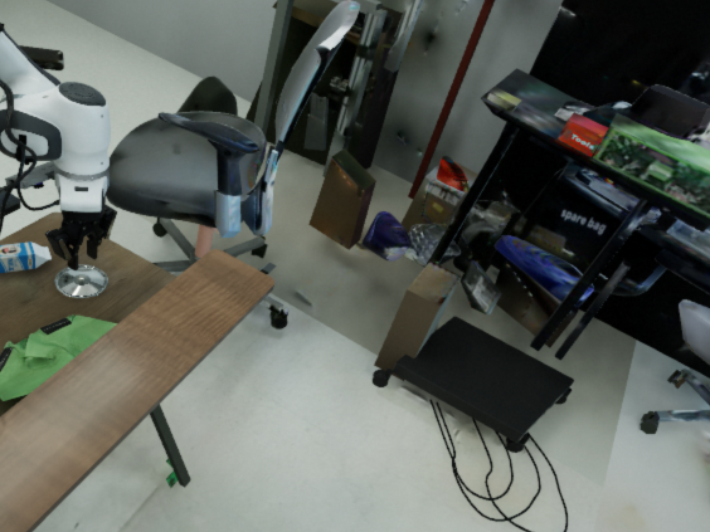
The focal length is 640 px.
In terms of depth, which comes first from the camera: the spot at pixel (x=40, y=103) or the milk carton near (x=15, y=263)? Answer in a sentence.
From the camera's viewpoint, the closer of the spot at pixel (x=40, y=103) and the milk carton near (x=15, y=263) is the spot at pixel (x=40, y=103).
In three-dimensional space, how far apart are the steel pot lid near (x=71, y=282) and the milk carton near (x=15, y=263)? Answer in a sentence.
The Euclidean distance from the steel pot lid near (x=71, y=282) to the milk carton near (x=15, y=263) measures 10.6 centimeters.
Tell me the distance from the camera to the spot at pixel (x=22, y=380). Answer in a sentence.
The camera is separated from the spot at pixel (x=22, y=380) by 103.3 centimeters.
